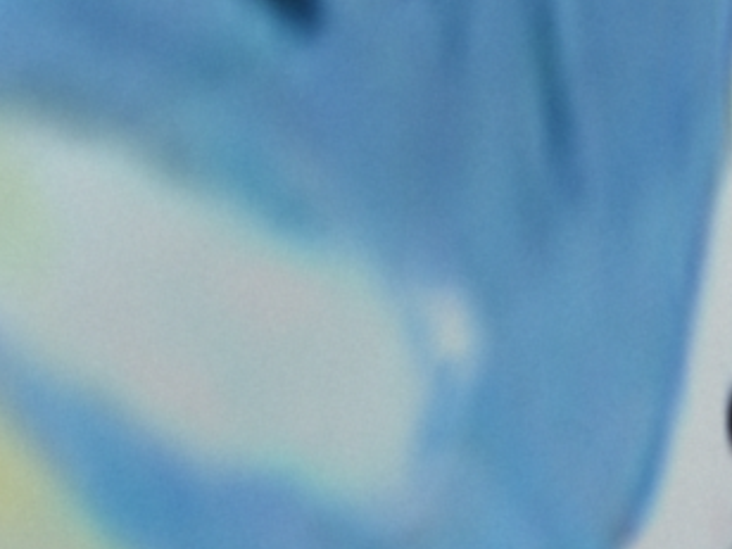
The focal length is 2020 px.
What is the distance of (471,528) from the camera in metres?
0.200

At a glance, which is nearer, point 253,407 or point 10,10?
point 10,10

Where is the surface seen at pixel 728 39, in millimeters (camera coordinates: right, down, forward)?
(37, -24, 203)

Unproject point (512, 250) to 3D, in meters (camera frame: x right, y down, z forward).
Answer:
(0.013, -0.002, 0.185)

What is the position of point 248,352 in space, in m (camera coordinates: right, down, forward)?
(-0.010, 0.006, 0.165)

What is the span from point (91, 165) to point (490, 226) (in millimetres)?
49

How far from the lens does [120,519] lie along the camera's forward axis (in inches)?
6.41

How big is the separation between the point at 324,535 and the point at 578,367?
3.2 centimetres

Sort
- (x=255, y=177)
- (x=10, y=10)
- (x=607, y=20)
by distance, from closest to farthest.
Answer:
(x=10, y=10)
(x=255, y=177)
(x=607, y=20)

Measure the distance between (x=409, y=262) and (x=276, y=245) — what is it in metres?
0.018

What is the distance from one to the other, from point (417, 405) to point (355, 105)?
0.037 m

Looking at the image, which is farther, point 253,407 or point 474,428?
point 474,428

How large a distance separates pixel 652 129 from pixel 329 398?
1.64 inches

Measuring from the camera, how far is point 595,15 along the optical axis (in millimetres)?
177

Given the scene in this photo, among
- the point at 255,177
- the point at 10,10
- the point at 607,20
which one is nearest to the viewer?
the point at 10,10

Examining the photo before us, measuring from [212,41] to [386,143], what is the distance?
0.024 metres

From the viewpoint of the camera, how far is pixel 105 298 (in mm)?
150

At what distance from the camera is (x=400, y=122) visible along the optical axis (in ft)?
0.543

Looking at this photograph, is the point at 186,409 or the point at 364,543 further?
the point at 364,543

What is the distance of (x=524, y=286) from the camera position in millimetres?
189

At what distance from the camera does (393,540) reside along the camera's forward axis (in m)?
0.193

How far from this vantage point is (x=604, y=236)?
19.3 centimetres

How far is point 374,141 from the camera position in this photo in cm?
16.4
